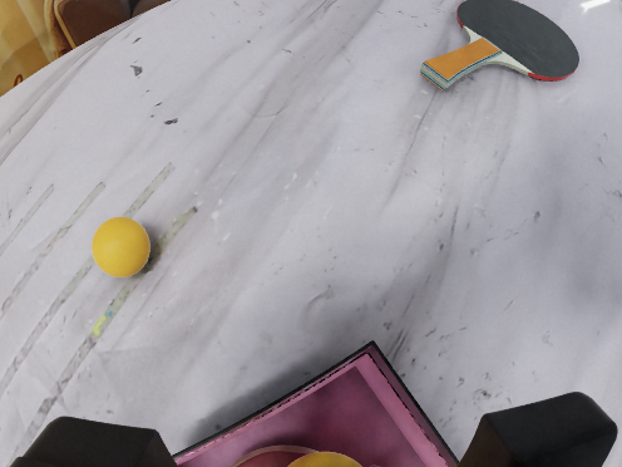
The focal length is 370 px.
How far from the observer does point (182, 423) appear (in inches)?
7.72

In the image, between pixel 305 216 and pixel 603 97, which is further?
pixel 603 97

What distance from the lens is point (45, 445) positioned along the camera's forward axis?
1.50 inches

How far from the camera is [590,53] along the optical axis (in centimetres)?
34.0

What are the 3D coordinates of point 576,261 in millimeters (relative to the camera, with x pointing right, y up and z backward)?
(199, -21, -232)

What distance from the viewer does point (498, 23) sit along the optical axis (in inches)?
13.25

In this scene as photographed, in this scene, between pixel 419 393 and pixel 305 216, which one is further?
pixel 305 216

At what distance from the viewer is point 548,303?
0.221 metres

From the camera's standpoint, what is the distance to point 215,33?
342 millimetres

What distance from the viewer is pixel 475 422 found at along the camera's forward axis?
19.2 centimetres

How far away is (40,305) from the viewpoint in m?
0.226

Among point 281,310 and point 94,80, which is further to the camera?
point 94,80

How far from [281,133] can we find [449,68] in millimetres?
156

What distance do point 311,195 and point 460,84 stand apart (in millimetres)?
180

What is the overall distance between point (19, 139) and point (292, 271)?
1.044 ft

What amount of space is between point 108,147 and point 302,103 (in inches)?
6.70

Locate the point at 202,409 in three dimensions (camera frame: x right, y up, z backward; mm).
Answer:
(-64, -105, -200)
